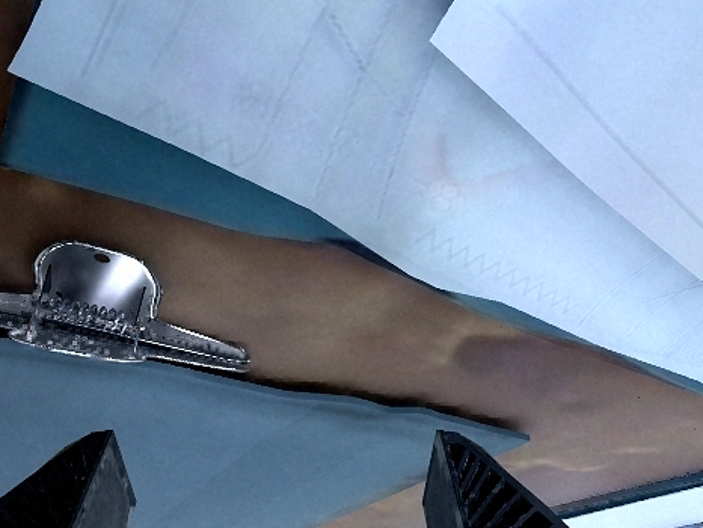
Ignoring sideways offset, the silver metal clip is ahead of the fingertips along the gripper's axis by 94 millimetres.
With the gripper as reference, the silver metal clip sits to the left.
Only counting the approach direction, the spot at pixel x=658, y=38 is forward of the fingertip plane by 40 millimetres.
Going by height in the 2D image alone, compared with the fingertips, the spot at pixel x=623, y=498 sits lower.
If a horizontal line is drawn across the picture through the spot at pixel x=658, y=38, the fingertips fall below it.
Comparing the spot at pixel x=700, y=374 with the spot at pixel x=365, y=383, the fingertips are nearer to the spot at pixel x=365, y=383.
